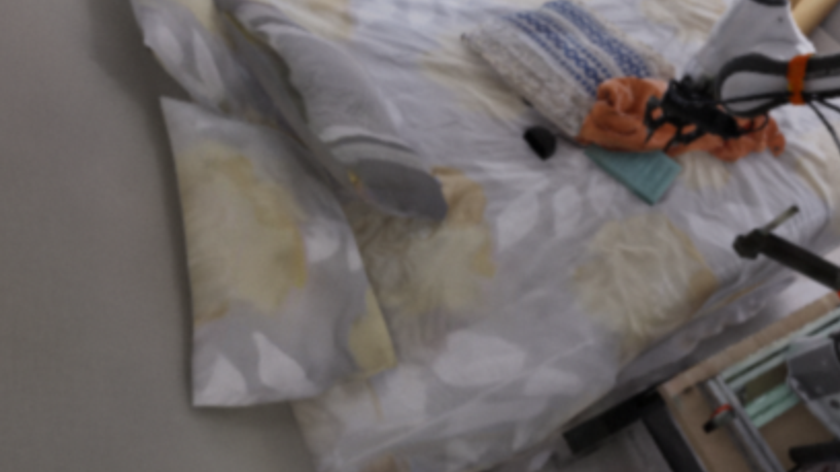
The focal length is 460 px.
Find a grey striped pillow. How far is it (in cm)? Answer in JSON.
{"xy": [336, 135], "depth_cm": 90.7}
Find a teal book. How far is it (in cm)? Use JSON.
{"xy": [651, 186], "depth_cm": 126.0}
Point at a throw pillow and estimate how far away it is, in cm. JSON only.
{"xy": [571, 60], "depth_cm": 131.9}
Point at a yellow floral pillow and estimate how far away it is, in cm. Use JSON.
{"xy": [200, 38], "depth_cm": 89.4}
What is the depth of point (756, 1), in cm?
73.3
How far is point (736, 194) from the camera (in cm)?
131.4
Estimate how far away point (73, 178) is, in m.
0.584
